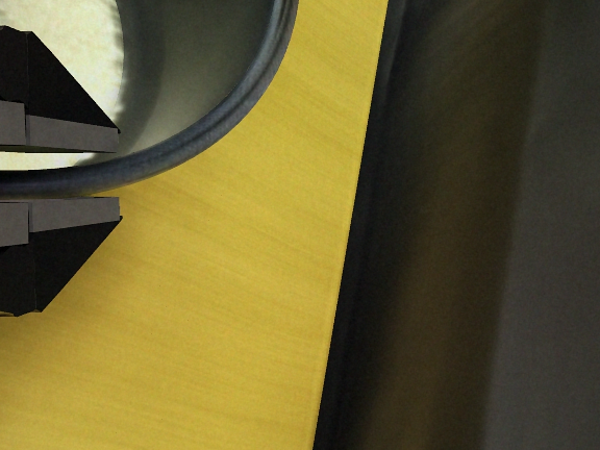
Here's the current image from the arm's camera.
Give me the depth of pixel x=369, y=265.
Answer:
Somewhere near 599 millimeters.
Which of pixel x=481, y=7 and pixel x=503, y=38 is the camera farther from?
Answer:
I'd go with pixel x=481, y=7.
Is pixel x=559, y=142 nearer to the point the photo was taken from than pixel x=352, y=370? True or false?
Answer:
True
Tell me how far into the scene pixel x=368, y=99 sits, measured from the camera.
Answer:
Looks like 608 millimeters.
Camera distance of pixel x=351, y=41?
Answer:
Looks like 612 millimeters.
how far away is pixel x=351, y=41 from pixel x=481, y=7
Answer:
Around 124 millimeters, point to point.
